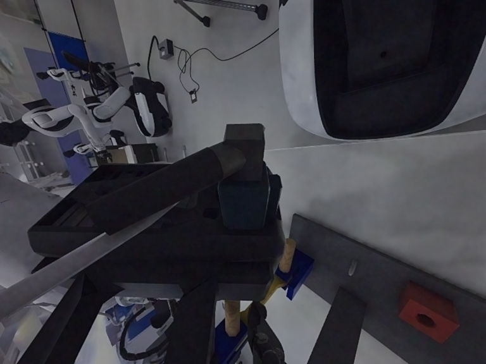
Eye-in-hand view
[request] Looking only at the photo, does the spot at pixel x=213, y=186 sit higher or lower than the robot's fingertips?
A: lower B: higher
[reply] B
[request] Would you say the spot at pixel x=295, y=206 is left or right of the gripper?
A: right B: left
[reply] A
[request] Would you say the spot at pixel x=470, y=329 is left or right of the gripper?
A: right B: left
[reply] A
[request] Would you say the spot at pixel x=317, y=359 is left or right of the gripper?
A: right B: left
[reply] A
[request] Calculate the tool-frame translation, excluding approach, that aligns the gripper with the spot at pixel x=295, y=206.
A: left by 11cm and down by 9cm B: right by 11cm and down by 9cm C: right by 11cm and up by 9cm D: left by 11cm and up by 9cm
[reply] C
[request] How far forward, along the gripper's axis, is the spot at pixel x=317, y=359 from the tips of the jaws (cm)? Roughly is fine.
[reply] 3cm.
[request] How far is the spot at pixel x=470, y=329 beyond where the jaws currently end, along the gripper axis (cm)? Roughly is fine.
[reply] 1cm.
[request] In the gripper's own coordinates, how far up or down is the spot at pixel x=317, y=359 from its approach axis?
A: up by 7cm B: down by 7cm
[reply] B
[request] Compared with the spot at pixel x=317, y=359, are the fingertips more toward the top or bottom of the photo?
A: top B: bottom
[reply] A
